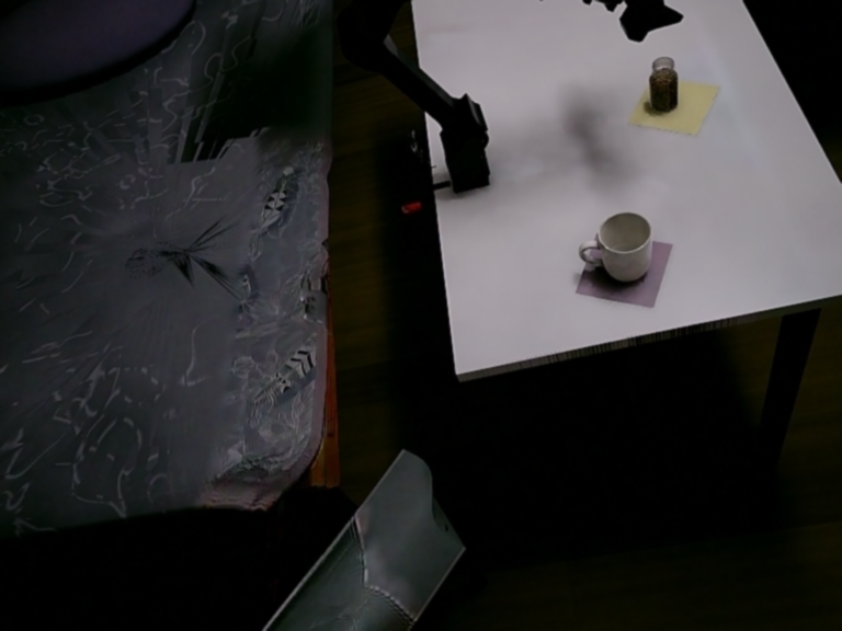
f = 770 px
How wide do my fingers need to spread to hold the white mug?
0.3 ft
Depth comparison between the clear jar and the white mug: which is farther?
the clear jar
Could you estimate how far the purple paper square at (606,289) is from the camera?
3.8 ft
